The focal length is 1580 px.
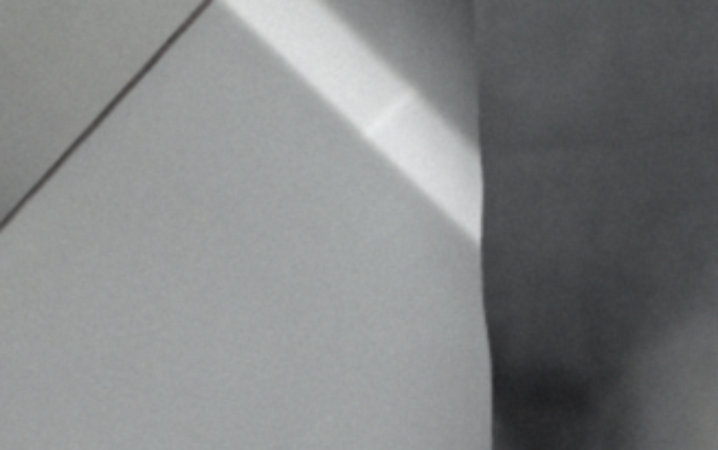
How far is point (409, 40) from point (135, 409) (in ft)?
0.181

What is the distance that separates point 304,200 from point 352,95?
13 millimetres

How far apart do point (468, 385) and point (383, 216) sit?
0.071 ft

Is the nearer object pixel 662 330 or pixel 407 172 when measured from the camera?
pixel 662 330

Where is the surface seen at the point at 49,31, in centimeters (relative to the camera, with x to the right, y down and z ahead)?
(-3.2, -2.0, 16.5)

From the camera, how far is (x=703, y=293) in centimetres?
13.0

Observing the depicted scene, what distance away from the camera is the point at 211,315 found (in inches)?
6.92

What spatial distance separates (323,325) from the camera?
174 mm

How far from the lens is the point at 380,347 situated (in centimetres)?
17.3

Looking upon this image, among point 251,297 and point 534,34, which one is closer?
point 534,34

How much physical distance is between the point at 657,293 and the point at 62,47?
0.071 m

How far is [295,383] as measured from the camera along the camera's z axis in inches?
6.97

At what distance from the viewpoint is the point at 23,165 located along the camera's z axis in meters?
0.172

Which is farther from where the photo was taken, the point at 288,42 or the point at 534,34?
the point at 288,42

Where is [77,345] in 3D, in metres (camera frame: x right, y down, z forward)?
(-0.032, 0.014, 0.181)

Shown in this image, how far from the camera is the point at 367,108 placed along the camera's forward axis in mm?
163

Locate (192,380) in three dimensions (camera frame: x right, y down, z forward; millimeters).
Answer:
(-19, 18, 180)

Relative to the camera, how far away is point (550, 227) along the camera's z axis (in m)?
0.123

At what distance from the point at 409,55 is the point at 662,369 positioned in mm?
47

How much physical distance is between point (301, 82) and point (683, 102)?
0.164ft

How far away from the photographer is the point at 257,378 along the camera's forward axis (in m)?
0.178
